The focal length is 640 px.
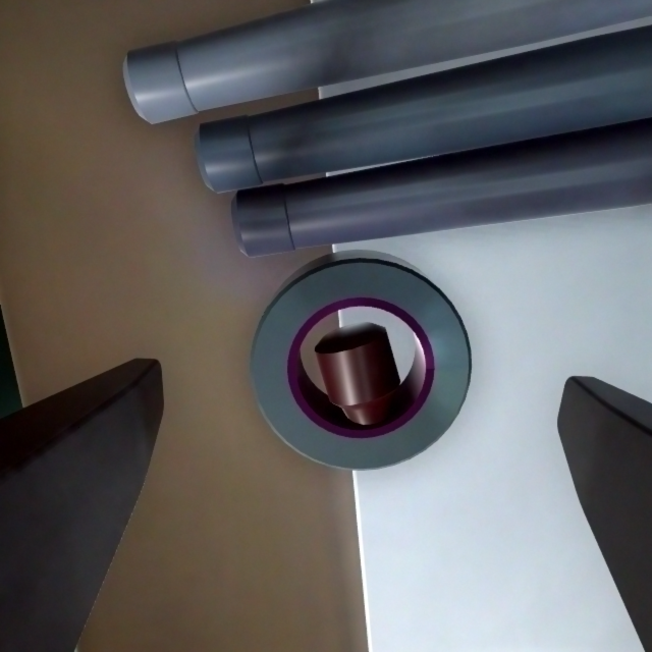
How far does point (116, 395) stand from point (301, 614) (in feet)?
0.340

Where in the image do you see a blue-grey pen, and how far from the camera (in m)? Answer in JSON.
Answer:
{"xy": [277, 142], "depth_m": 0.118}

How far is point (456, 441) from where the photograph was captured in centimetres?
14.6

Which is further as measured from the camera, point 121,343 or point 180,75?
point 121,343

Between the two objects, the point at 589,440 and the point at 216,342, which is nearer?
the point at 589,440

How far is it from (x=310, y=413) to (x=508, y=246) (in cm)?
5.5

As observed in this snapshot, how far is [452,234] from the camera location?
0.136 m

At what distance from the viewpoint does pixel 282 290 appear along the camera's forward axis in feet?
0.403

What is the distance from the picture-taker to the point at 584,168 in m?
0.117

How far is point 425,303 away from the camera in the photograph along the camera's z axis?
123 millimetres

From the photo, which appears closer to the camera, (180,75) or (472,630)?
(180,75)

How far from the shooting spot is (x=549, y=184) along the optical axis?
0.118 metres

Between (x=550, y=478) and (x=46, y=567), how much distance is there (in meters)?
0.114

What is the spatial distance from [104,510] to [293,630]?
3.89 inches

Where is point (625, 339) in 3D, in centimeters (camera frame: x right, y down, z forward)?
(6.6, 0.3, 14.1)

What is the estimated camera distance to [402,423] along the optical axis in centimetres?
12.8

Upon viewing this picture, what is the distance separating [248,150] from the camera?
11.9 cm

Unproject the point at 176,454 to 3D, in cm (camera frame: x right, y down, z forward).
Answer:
(-3.6, 3.1, 15.5)
